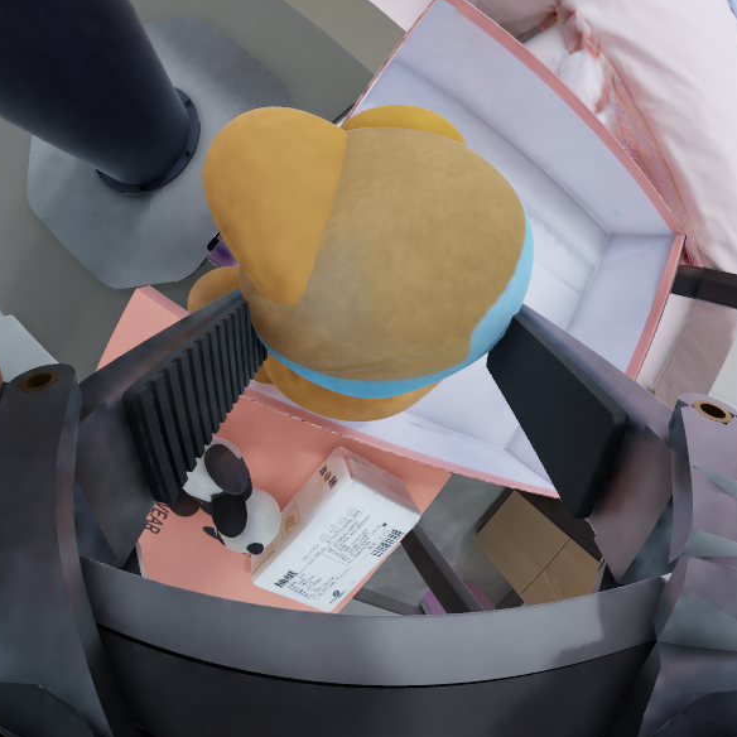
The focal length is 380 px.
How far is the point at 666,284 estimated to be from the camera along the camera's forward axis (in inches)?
11.09

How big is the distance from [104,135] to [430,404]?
47.5 centimetres

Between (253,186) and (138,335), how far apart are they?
235 mm

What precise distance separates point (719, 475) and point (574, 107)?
1.010 ft

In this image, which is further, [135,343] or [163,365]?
[135,343]

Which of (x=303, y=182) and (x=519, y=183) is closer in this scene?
(x=303, y=182)

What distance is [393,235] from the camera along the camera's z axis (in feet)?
0.227

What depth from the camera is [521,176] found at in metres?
0.322

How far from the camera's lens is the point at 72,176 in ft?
1.615

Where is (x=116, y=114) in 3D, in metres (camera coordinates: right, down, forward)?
(-0.283, -0.268, 0.288)

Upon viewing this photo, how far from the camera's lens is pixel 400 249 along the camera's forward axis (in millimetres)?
69

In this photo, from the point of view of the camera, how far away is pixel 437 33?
206 millimetres

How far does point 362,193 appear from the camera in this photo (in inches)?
2.73

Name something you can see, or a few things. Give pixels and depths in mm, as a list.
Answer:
- white tissue pack (331, 521): 272 mm
- brown plush bear (417, 241): 69 mm

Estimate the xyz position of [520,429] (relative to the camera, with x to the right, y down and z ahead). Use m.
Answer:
(0.169, 0.071, 0.401)

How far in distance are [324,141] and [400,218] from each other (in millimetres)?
25

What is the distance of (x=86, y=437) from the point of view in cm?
3.7

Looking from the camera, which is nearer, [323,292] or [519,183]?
[323,292]
